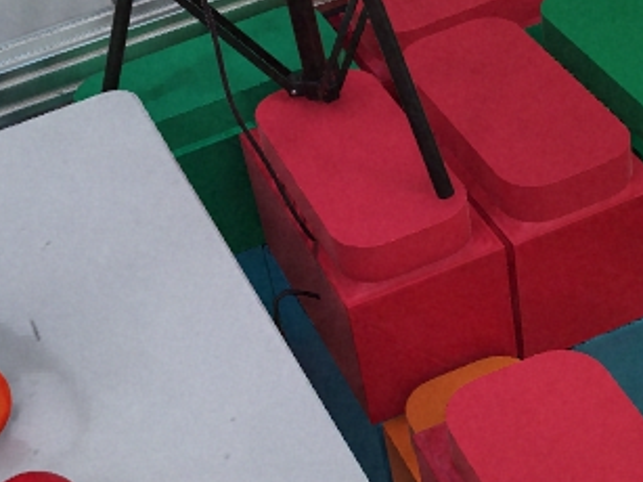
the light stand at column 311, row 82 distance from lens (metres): 1.36
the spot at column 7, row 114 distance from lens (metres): 1.48
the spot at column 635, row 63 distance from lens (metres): 1.34
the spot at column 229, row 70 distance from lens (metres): 1.45
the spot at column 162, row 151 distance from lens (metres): 1.27
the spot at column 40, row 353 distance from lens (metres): 1.09
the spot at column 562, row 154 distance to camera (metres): 1.25
